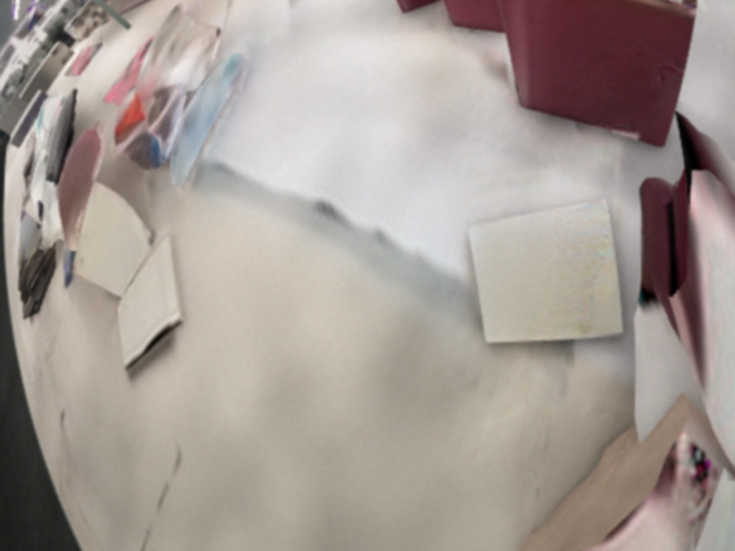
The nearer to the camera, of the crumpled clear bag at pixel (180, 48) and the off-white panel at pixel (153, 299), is the off-white panel.
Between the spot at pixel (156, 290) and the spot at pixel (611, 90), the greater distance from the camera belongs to the spot at pixel (156, 290).
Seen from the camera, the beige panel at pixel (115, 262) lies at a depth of 30.1 in.
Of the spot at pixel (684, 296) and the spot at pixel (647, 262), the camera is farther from the spot at pixel (647, 262).
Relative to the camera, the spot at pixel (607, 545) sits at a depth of 6.6 in.
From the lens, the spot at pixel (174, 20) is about 35.9 in away.
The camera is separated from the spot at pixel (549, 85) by 16.6 in.
